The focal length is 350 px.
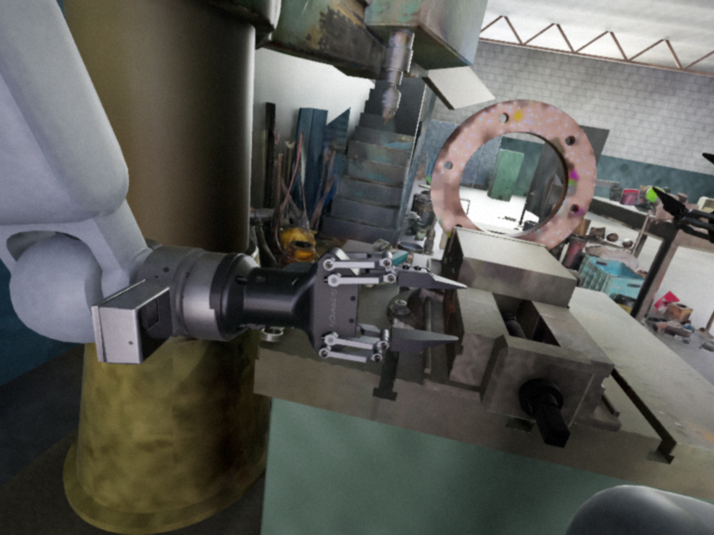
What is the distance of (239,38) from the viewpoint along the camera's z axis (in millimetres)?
622

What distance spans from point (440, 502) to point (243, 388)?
19.33 inches

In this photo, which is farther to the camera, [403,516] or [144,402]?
[144,402]

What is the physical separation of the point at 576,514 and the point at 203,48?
72.1 cm

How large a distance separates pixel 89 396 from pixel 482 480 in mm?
754

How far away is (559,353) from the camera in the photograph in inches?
12.50

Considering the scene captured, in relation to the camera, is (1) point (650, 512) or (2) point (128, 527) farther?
(2) point (128, 527)

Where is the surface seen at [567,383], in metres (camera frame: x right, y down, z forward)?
(0.197, 0.108, 0.311)

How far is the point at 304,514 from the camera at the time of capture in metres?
0.585

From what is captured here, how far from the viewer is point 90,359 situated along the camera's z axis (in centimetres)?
72.4

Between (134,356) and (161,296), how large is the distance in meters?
0.041

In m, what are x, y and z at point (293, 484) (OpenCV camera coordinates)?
(-0.097, 0.345, 0.566)

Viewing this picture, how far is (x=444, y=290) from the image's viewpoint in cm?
56.3

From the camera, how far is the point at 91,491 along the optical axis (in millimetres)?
782

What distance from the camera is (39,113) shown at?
0.218 m

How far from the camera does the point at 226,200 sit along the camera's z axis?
690mm

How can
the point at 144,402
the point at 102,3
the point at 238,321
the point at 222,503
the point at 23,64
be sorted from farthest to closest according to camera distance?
the point at 222,503 > the point at 144,402 > the point at 102,3 > the point at 238,321 > the point at 23,64

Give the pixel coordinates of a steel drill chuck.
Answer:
(388, 109)

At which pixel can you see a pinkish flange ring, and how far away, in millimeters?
[472, 131], 556 millimeters
